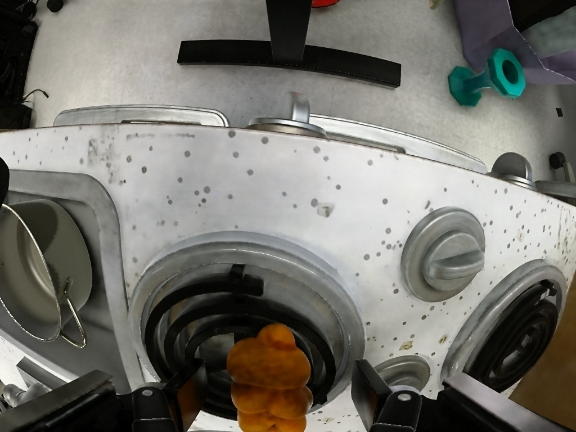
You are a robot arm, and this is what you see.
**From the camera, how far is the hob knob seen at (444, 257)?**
Approximately 11.1 cm

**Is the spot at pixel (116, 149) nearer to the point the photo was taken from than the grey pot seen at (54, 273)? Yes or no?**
Yes

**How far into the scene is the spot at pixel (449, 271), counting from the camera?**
Approximately 10.4 cm

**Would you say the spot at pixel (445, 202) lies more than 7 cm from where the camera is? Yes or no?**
Yes

